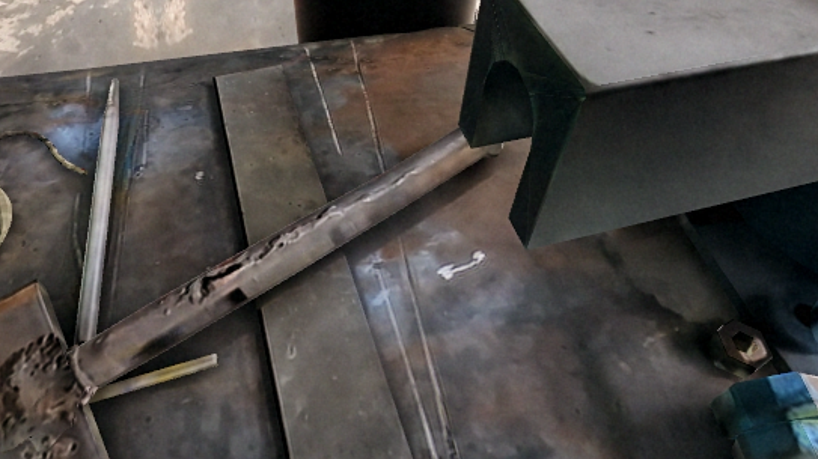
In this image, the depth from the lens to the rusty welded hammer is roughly 0.250 m.
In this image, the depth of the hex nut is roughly 0.263 m.
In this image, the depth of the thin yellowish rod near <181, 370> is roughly 0.264 m.
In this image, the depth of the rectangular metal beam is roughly 0.170 m.
